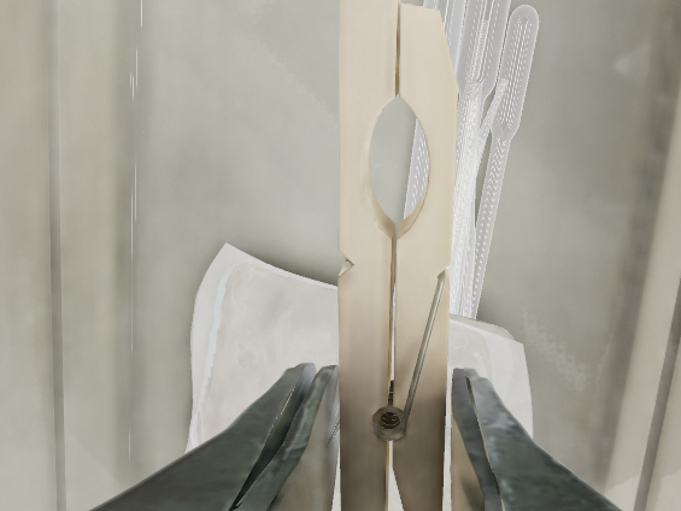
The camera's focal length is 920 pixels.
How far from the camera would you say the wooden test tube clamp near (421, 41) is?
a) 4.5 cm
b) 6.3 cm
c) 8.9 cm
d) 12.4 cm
d) 12.4 cm

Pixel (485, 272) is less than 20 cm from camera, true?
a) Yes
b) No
b) No

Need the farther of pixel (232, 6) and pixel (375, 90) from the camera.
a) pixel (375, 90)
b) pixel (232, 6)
b) pixel (232, 6)

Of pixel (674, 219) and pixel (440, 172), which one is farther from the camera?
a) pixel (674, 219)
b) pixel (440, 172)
a) pixel (674, 219)

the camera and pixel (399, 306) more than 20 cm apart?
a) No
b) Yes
a) No

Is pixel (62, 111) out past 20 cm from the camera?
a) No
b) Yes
b) Yes

